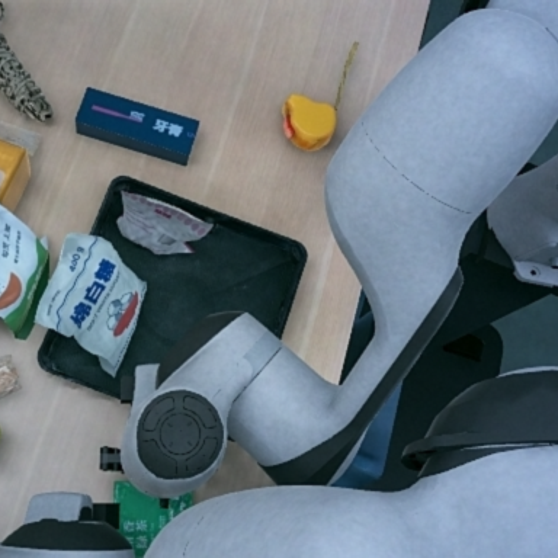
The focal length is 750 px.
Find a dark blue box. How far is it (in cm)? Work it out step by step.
Location: (115, 115)
Edges: (78, 109), (193, 143)
Apparent size = sqrt((193 - 78)**2 + (143 - 109)**2) = 120 px
Actual size ~ 16.1 cm
Depth = focal length * actual size / apparent size = 750 * 16.1 / 120 = 100.6 cm
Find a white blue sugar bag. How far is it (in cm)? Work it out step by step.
Location: (100, 301)
Edges: (77, 340), (114, 248)
Apparent size = sqrt((114 - 77)**2 + (340 - 248)**2) = 99 px
Actual size ~ 11.5 cm
Depth = focal length * actual size / apparent size = 750 * 11.5 / 99 = 87.1 cm
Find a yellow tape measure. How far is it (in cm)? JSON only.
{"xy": [314, 128], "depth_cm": 104.8}
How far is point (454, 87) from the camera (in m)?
0.468
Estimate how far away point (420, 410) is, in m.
1.668
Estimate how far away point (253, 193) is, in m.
1.048
